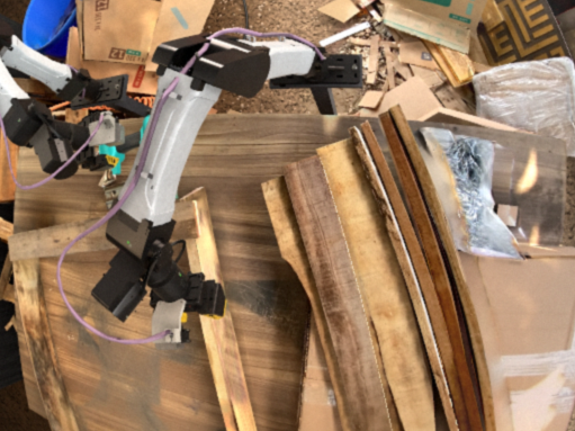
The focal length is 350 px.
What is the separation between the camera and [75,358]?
34.86 inches

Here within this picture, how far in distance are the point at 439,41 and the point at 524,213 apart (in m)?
0.993

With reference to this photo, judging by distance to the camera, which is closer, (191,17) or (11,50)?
(11,50)

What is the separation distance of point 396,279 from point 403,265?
4.0cm

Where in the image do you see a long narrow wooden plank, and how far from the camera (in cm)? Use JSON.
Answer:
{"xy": [20, 256], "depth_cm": 79.7}

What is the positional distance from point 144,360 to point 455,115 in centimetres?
122.6

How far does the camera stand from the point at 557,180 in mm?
635

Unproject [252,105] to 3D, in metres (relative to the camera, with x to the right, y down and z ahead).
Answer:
(-0.157, -0.506, 1.559)

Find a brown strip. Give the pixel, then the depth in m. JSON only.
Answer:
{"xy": [415, 254], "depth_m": 0.565}

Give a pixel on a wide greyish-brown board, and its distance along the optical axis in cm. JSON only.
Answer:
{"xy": [364, 384], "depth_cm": 58.2}

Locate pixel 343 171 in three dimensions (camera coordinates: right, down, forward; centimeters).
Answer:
(10.0, -7.8, 61.9)

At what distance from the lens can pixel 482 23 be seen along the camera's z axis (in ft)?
4.258

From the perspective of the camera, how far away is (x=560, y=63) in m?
0.967

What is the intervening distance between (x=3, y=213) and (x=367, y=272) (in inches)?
86.71

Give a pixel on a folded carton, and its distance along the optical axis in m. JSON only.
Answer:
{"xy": [124, 30], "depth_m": 1.348}

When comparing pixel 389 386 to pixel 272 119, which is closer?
pixel 389 386

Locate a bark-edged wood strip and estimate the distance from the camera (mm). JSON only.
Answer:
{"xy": [423, 319], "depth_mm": 556}

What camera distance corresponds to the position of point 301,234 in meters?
0.632

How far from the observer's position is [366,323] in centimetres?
58.7

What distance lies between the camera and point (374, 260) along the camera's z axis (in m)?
0.605

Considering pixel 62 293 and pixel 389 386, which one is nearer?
pixel 62 293

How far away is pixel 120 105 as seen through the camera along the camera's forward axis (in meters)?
0.957
